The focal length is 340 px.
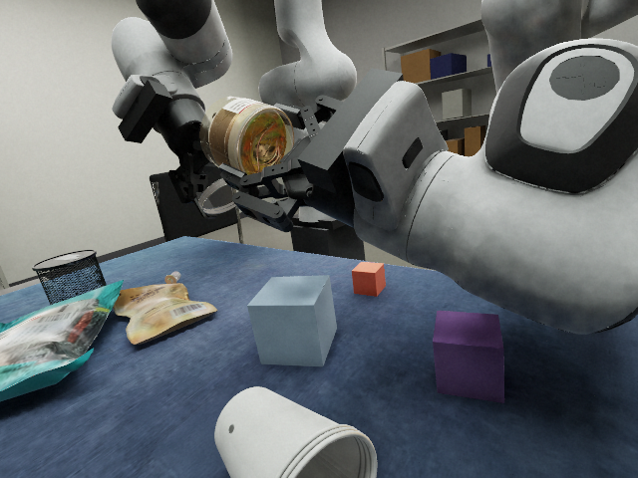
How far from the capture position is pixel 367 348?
35.7cm

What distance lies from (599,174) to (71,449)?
42.3 cm

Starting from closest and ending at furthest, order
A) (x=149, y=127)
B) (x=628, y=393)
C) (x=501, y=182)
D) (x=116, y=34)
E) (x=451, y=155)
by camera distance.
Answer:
(x=501, y=182) → (x=451, y=155) → (x=628, y=393) → (x=149, y=127) → (x=116, y=34)

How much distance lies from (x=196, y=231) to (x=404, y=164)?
56.11 inches

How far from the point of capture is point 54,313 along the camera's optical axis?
0.463 m

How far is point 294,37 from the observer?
77.5 cm

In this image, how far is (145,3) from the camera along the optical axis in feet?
1.472

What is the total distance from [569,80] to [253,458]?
277mm

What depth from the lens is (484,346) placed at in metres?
0.255

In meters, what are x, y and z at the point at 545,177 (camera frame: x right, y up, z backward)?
(0.128, 0.035, -0.193)

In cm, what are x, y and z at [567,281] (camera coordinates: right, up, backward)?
(13.3, -2.3, -18.2)

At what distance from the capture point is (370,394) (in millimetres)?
292

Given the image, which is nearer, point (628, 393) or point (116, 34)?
point (628, 393)

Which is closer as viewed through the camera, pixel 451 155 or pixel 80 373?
pixel 451 155

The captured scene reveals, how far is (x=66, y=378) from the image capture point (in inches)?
14.98

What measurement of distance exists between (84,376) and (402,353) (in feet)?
1.141

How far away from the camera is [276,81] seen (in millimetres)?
817
